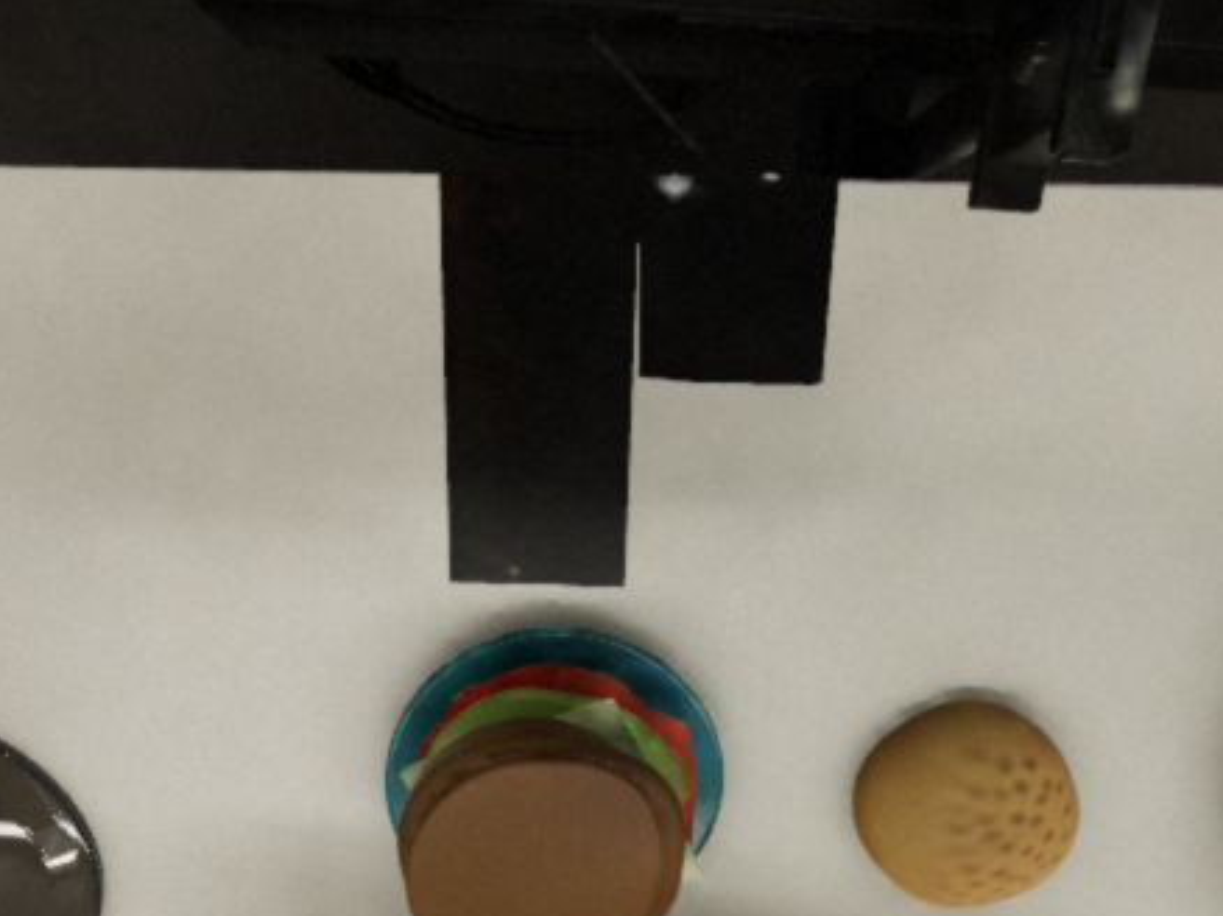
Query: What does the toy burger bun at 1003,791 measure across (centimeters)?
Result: approximately 6.3 centimeters
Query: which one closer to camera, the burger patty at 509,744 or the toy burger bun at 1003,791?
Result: the burger patty
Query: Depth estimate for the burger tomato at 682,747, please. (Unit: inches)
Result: approximately 7.4 inches
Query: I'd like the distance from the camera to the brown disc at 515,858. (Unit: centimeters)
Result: approximately 16.3 centimeters
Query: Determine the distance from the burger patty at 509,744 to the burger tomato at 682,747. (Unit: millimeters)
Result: approximately 51 millimeters
